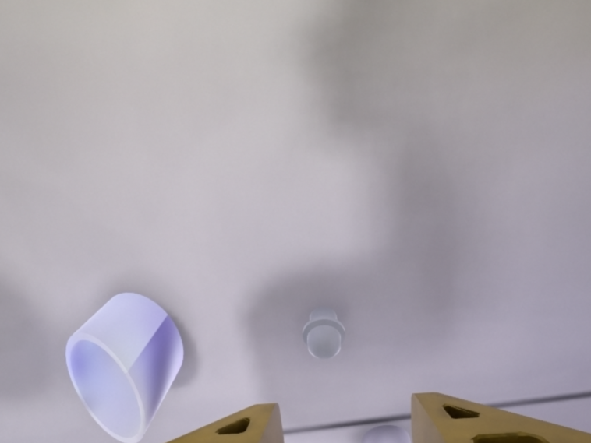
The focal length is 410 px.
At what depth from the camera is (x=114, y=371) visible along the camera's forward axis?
117 mm

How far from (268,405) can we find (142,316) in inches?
1.63

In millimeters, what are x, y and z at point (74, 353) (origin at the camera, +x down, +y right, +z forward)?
(33, -53, 103)

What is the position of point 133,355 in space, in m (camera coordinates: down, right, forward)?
(0.032, -0.037, 0.098)

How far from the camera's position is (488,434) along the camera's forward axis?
6.5cm

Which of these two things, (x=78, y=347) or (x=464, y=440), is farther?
(x=78, y=347)

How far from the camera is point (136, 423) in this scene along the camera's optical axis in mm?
108

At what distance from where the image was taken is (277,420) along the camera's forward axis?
8.7cm

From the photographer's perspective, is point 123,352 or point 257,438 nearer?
point 257,438

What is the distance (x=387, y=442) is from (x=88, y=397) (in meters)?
0.086

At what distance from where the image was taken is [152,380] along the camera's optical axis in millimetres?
101

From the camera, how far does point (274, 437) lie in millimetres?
83

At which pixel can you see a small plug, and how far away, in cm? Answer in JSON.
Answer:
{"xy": [321, 342], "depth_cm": 10.0}

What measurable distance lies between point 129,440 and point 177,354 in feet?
0.074

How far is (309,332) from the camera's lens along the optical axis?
10.4cm

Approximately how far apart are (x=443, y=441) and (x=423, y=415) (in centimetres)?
1.2

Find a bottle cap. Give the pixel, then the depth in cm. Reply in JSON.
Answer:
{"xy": [136, 367], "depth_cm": 9.7}

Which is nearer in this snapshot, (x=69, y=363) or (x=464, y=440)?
(x=464, y=440)

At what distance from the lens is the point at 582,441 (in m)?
0.060
